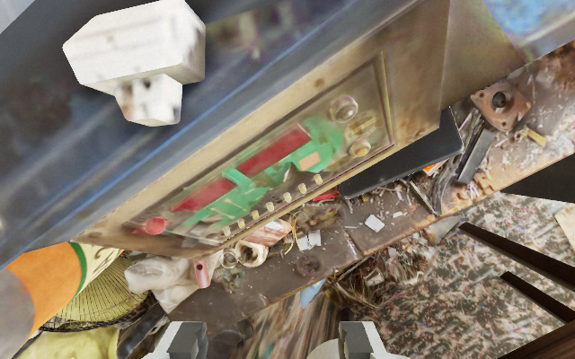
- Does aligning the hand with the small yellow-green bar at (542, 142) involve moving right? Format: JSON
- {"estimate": true}
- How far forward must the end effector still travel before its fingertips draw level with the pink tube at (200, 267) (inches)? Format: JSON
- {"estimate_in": 8.7}
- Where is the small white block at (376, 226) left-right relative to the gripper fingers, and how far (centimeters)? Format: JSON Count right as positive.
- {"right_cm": 13.4}
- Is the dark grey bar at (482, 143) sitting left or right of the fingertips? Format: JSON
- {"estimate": "right"}
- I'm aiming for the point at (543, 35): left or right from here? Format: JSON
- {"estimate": "right"}
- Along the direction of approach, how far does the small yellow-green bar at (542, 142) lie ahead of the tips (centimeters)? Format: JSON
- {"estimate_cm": 21.3}
